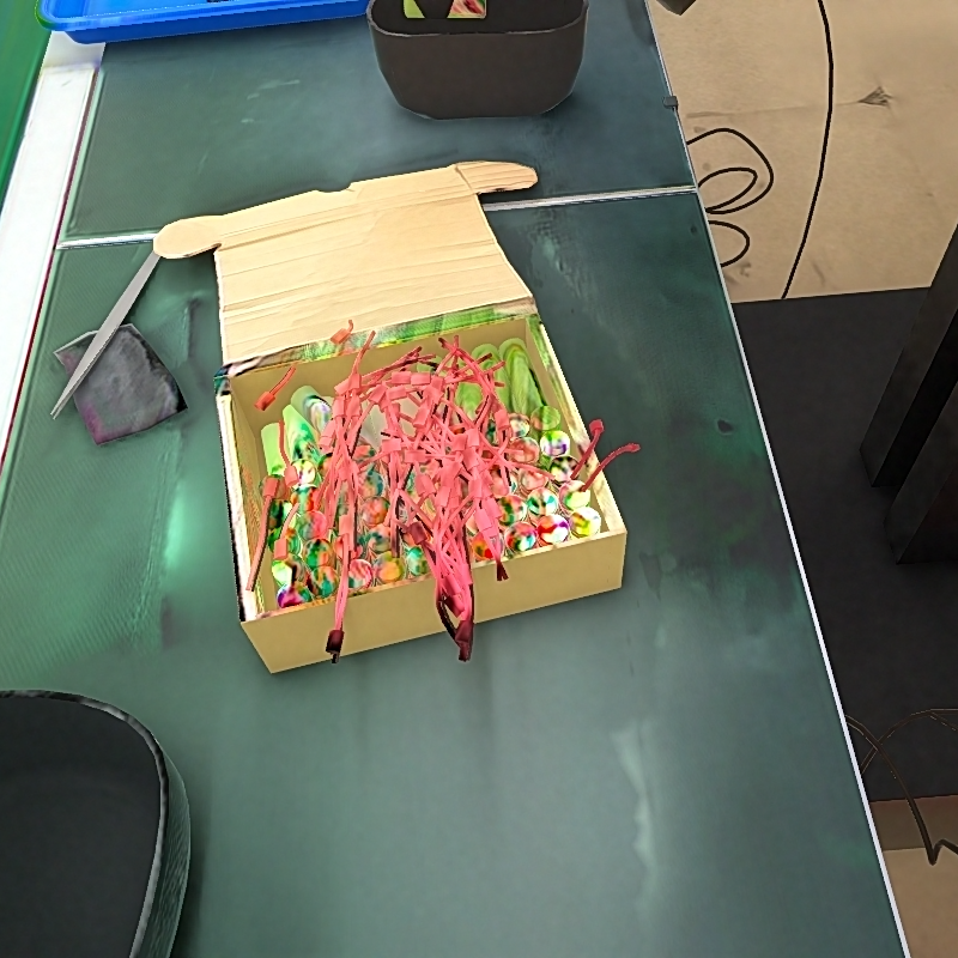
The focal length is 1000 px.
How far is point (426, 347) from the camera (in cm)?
49.7
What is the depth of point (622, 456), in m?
0.51
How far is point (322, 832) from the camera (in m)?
0.41
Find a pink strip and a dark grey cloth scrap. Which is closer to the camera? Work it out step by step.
Pink strip: at (484, 508), depth ≈ 41.3 cm
Dark grey cloth scrap: at (145, 396), depth ≈ 53.9 cm
Comparison: 41.3 < 53.9
Closer: pink strip
